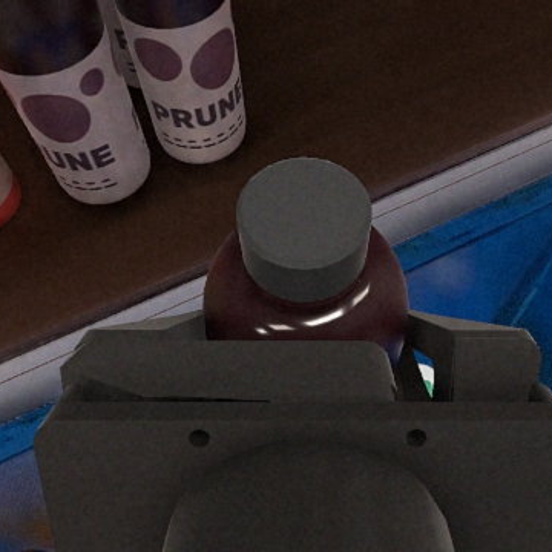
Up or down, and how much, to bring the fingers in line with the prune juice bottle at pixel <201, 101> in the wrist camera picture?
2 in up
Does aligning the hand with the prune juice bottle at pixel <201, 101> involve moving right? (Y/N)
N
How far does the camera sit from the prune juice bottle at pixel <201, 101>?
roughly 15 in
